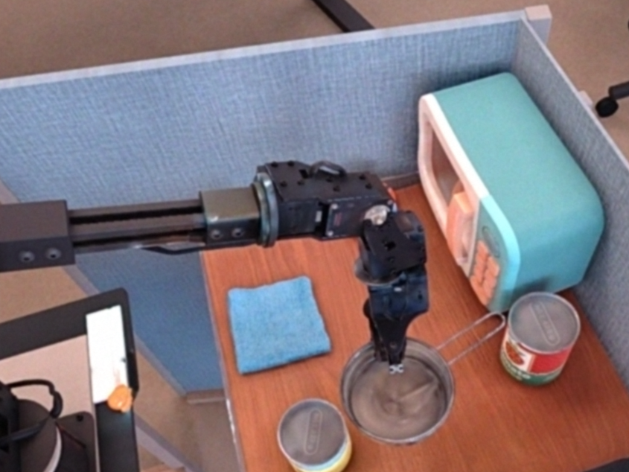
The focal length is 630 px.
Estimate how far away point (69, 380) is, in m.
0.713
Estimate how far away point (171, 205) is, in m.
0.391
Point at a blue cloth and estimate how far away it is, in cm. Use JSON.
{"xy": [294, 316], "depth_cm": 71.7}
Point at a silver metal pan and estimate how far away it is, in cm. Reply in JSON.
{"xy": [372, 386], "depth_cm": 56.2}
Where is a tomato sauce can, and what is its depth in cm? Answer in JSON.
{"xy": [528, 370], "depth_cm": 62.4}
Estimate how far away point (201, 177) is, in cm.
83.1
